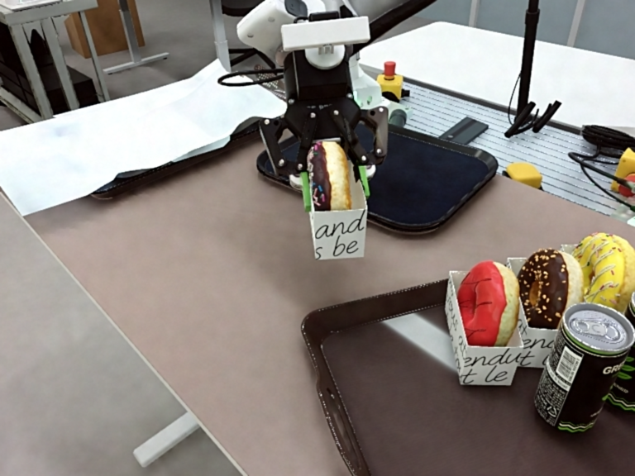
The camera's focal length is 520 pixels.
[INFO] lens-to-surface at column 269, row 350 distance (cm): 56
[INFO] dist the surface at column 223, row 130 to the white paper at column 170, row 127 (cm): 10
[INFO] the white paper at column 170, row 127-the black drink can at column 575, row 359 closer to camera: black drink can
